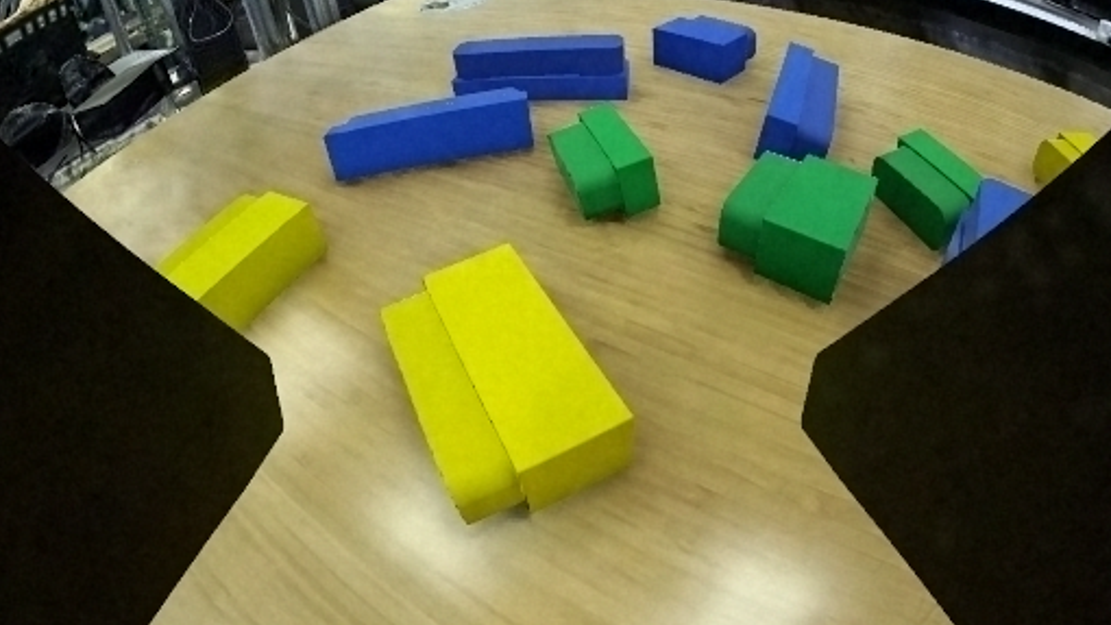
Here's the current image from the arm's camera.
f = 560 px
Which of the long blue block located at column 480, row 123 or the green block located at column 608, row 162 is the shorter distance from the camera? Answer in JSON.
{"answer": "green block"}
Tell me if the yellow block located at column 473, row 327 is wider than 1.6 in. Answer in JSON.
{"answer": true}
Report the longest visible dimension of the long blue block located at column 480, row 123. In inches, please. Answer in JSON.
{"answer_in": 5.0}
